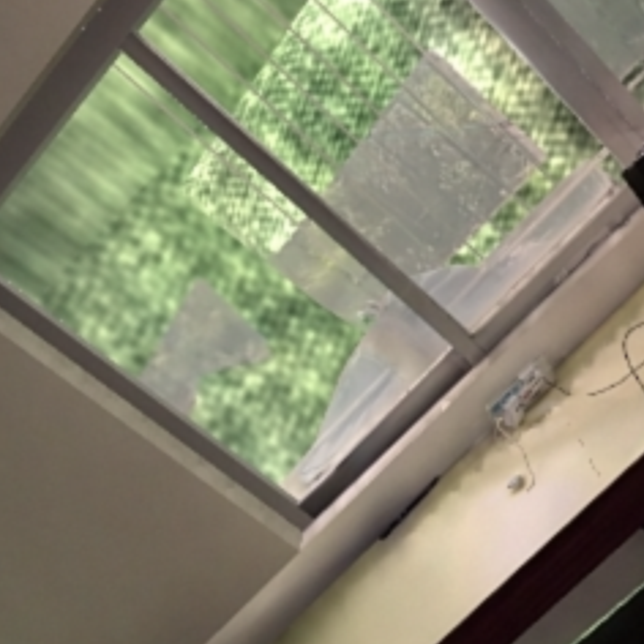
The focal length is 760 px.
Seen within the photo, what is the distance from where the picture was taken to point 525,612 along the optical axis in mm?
1617

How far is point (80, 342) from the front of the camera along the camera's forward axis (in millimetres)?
2245

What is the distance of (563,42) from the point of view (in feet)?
6.123

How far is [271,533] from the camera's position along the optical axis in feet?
7.501

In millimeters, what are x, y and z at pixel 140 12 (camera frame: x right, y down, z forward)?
(-423, -742, 1919)

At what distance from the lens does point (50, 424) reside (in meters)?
2.214

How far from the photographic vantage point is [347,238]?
2.062m

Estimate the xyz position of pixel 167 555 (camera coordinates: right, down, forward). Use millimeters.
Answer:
(-446, 699, 2329)

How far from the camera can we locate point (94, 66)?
6.450 ft

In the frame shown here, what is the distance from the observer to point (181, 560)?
2.333m

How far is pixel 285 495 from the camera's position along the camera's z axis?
2.368 metres
